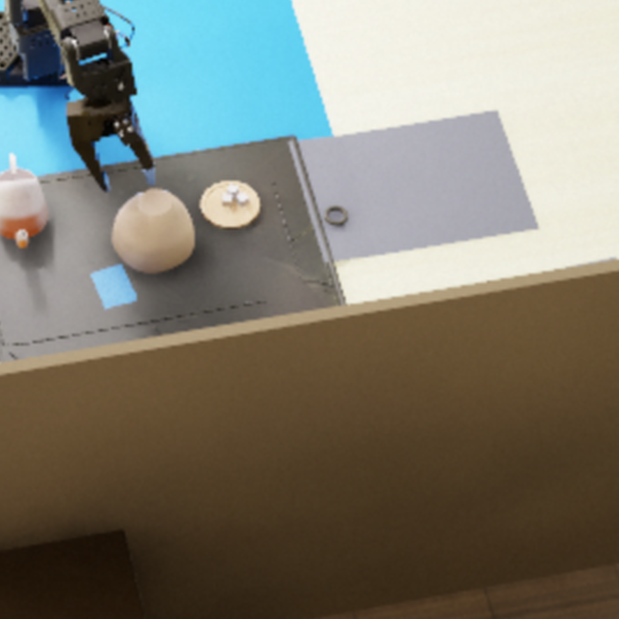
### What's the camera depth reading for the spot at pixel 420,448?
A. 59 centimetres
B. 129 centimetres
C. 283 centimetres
C.

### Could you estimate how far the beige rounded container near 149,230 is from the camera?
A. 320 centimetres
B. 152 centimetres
A.

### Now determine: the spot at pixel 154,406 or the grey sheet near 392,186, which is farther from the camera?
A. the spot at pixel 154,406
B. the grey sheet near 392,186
B.

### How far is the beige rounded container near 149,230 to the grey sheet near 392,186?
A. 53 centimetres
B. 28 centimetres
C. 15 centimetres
B.

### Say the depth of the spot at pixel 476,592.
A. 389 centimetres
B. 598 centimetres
A.

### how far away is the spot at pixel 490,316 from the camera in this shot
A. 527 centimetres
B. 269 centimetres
B.

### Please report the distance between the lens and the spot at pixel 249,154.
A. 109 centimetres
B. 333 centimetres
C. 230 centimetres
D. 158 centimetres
B.

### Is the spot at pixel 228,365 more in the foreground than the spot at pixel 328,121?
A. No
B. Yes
B.

